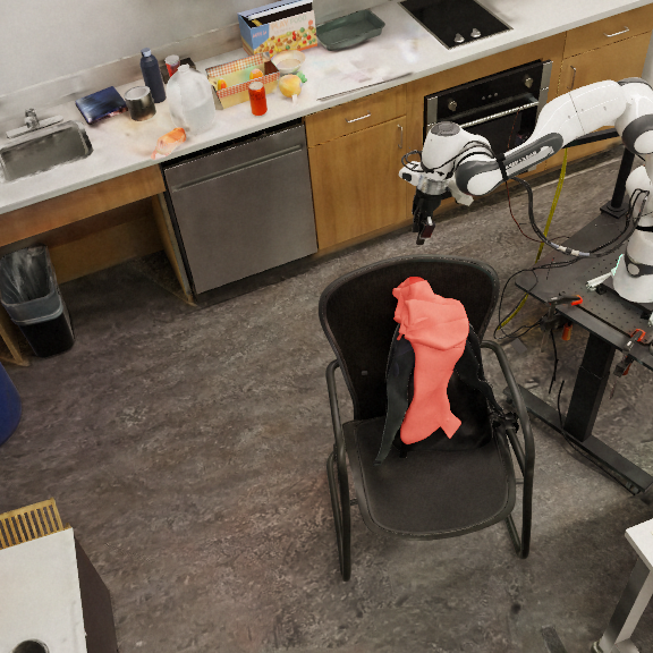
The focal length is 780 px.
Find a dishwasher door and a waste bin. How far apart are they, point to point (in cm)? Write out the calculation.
Dishwasher door: at (266, 220), depth ≈ 341.4 cm
Waste bin: at (31, 306), depth ≈ 331.7 cm
Offset across the image ≈ 107.5 cm
Depth offset = 341.4 - 331.7 = 9.7 cm
Total distance = √(offset across the image² + depth offset²) = √(107.5² + 9.7²) = 107.9 cm
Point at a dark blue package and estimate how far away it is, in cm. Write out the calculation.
Location: (95, 105)
Edge pixels: (81, 113), (122, 97)
Apparent size = √((122 - 81)² + (113 - 97)²) = 44 px
True size ≈ 18.2 cm
Depth = focal length × true size / apparent size = 780 × 18.2 / 44 = 322.6 cm
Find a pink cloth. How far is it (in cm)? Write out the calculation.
Location: (440, 323)
Edge pixels: (429, 284), (437, 429)
Apparent size = √((437 - 429)² + (429 - 284)²) = 145 px
True size ≈ 44.5 cm
Depth = focal length × true size / apparent size = 780 × 44.5 / 145 = 239.4 cm
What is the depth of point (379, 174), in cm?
347.6
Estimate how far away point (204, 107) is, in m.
3.027
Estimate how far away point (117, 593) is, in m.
2.768
